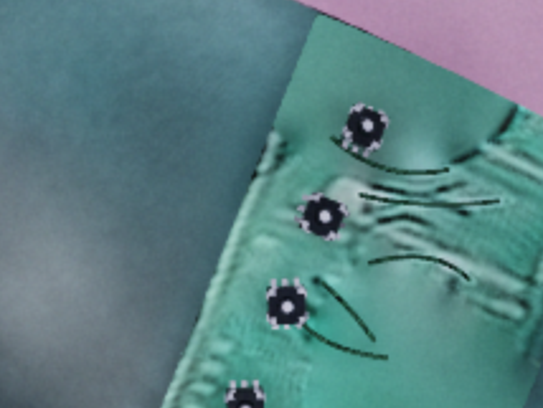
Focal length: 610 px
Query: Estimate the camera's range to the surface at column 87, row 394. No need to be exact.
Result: roughly 0.12m
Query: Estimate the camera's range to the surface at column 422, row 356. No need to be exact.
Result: roughly 0.12m
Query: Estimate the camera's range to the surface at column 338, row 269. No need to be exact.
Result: roughly 0.12m
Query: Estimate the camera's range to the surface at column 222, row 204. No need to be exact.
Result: roughly 0.13m
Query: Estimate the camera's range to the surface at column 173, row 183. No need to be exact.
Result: roughly 0.13m
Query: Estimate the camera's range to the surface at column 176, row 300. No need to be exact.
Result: roughly 0.13m
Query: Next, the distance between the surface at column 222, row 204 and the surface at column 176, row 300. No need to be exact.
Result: roughly 0.02m
